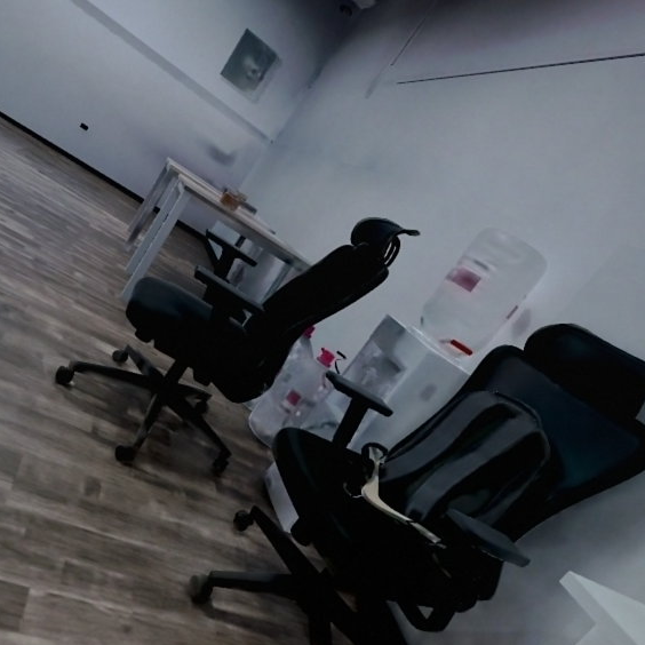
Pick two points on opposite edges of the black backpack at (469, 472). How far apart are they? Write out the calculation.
Actual size ≈ 32.6 cm
Edges: (428, 424), (504, 513)
Size in the image = √((504 − 428)² + (513 − 424)²) = 117 px
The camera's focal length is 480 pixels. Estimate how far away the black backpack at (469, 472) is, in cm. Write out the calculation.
Distance from the camera = focal length × actual size ÷ size in the image = 480 × 32.6 ÷ 117 = 133.7 cm
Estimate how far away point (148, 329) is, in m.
1.521
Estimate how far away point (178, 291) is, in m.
1.902
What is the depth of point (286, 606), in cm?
142.1
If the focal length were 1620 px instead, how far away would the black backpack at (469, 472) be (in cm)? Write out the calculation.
Distance from the camera = focal length × actual size ÷ size in the image = 1620 × 32.6 ÷ 117 = 451.4 cm
